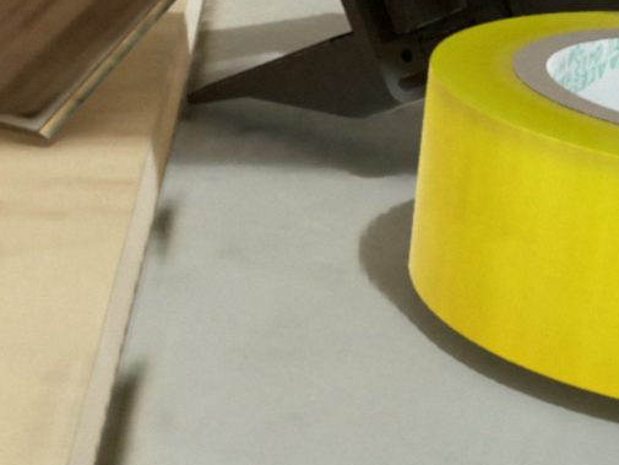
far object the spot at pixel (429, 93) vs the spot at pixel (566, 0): The spot at pixel (566, 0).
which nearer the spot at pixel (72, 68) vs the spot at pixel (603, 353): The spot at pixel (603, 353).
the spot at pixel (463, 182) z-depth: 344 millimeters.
